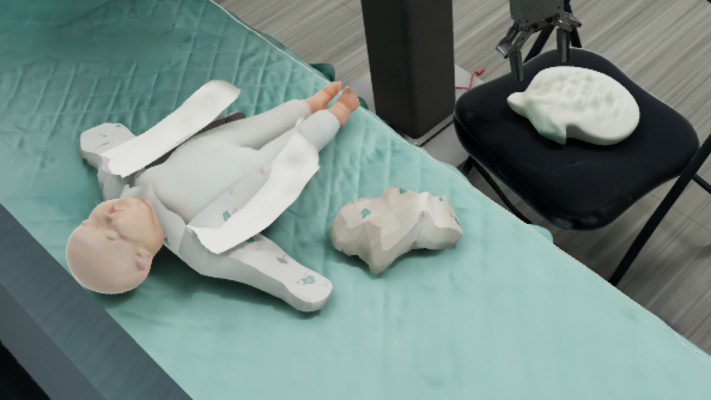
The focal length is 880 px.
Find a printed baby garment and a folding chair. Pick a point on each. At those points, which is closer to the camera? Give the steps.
Printed baby garment: at (392, 231), depth ≈ 123.7 cm
Folding chair: at (560, 183), depth ≈ 166.0 cm
Depths: 123.7 < 166.0
Closer: printed baby garment
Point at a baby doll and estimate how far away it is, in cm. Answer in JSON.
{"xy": [152, 175], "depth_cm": 125.4}
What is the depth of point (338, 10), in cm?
266.1
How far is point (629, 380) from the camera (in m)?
1.138
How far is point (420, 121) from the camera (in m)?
2.192
